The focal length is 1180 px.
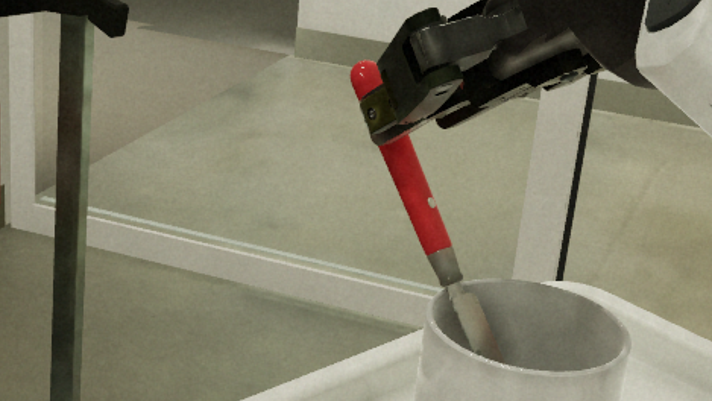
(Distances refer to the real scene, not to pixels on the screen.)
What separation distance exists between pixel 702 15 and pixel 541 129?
1.78 metres

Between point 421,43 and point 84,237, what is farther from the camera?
point 84,237

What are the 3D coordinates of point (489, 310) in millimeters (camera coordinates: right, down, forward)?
(57, 47, 504)

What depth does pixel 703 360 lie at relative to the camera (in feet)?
2.03

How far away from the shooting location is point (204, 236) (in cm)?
237.6

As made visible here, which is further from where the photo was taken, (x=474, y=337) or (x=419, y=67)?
(x=474, y=337)

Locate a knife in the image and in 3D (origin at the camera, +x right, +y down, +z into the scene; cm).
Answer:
(437, 245), at (3.3, 1.8, 48.2)

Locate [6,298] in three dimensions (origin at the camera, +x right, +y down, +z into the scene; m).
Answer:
(-0.659, 0.185, 2.194)

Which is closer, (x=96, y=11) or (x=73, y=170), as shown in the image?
(x=96, y=11)

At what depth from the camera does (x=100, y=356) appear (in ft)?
6.66

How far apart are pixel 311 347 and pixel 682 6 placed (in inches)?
74.24

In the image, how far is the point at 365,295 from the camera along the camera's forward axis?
2258 mm

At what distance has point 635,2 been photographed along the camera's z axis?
0.34 m

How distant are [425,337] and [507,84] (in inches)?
4.38

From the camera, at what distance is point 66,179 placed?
0.56m

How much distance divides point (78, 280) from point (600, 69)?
11.10 inches

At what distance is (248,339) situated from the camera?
214.0 centimetres

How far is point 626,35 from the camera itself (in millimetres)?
352
